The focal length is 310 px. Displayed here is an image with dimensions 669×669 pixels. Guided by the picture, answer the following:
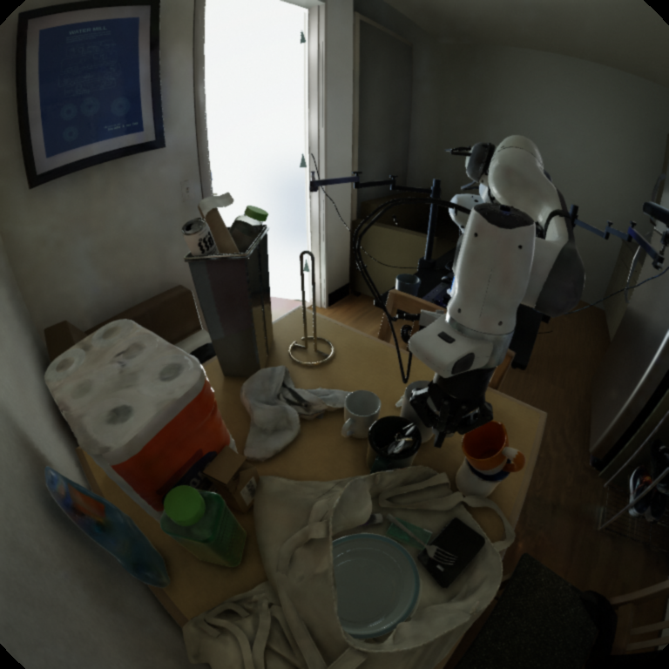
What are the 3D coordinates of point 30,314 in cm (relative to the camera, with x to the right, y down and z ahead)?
(-127.3, -8.6, 87.6)

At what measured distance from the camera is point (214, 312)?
69.4 centimetres

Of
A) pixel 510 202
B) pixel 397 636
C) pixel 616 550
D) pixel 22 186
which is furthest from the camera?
pixel 616 550

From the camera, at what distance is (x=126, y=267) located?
1207 mm

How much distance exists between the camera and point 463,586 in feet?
1.249

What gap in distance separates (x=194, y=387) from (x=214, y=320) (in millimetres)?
342

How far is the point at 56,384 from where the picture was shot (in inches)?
14.45

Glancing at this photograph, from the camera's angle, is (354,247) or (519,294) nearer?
(519,294)

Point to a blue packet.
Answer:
[95,514]

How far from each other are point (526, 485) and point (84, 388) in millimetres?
847

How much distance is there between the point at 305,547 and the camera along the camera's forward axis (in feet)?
1.240

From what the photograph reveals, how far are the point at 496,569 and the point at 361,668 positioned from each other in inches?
11.26

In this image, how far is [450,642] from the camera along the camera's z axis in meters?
0.255

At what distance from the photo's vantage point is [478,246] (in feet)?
0.929

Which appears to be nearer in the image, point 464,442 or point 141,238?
point 464,442

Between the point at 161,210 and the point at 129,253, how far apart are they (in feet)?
0.831

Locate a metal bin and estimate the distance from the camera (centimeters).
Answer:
(247, 328), 72.2 centimeters

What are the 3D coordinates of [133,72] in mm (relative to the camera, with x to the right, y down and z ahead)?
(-844, -1100, 794)

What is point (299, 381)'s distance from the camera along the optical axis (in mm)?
815

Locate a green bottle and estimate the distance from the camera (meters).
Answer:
(227,547), 0.381 meters

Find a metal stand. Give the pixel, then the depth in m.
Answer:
(314, 342), 0.885 m
